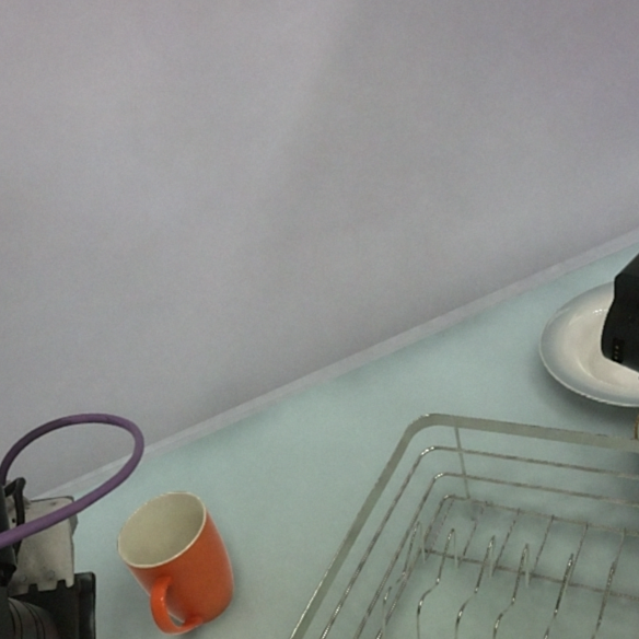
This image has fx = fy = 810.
Input: What's the range from the camera to pixel <335, 612>?
(A) 0.609 meters
(B) 1.124 meters
(C) 2.075 meters
(D) 0.330 meters
Output: (A)
Input: What's the range from the camera to the orange mug at <179, 578>?
(A) 1.646 meters
(B) 1.064 meters
(C) 0.689 meters
Output: (C)
Input: What's the range from the camera to pixel <522, 286>?
(A) 0.533 meters
(B) 1.894 meters
(C) 1.005 meters
Output: (C)
